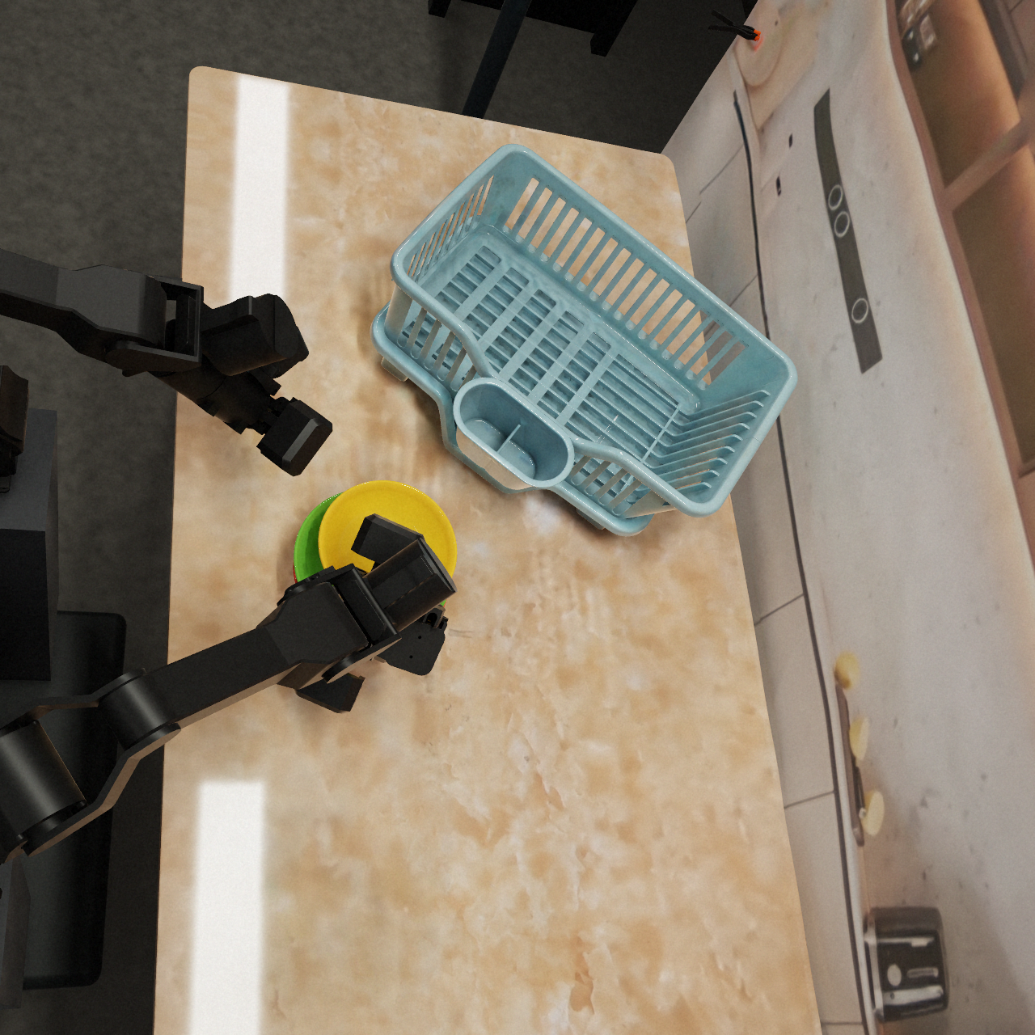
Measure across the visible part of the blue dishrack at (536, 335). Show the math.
Actual span: about 45.1 cm
Edge pixels: (409, 234), (730, 491)
Apparent span = sqrt((730 - 409)^2 + (491 - 234)^2) = 411 px
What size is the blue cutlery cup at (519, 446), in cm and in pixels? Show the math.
Actual span: about 14.7 cm
Edge pixels: (456, 395), (562, 480)
Apparent span = sqrt((562 - 456)^2 + (480 - 395)^2) = 136 px
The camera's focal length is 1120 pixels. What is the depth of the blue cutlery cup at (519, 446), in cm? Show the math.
Depth = focal length * actual span / apparent span = 1120 * 14.7 / 136 = 121.1 cm
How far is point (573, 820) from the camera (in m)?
1.229
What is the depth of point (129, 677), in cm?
73.7
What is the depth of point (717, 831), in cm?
128.4
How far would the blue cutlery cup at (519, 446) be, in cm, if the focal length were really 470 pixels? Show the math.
Depth = focal length * actual span / apparent span = 470 * 14.7 / 136 = 50.8 cm
